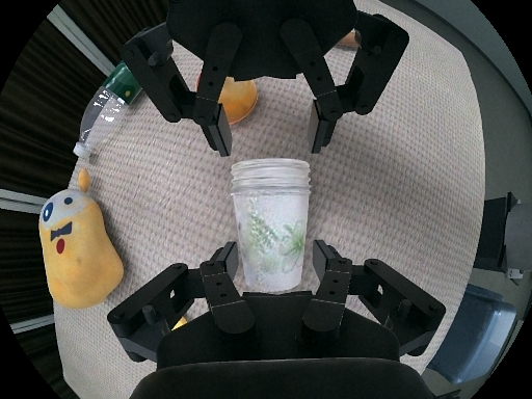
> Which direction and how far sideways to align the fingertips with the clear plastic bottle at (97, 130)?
From here, 0.247 m left.
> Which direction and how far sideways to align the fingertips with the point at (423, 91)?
From here, 0.260 m right.
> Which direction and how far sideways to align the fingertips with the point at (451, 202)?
From here, 0.267 m right.
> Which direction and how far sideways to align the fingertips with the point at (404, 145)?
From here, 0.178 m right.
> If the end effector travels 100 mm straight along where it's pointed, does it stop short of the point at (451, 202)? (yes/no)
no
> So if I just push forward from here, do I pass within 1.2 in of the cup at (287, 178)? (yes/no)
no
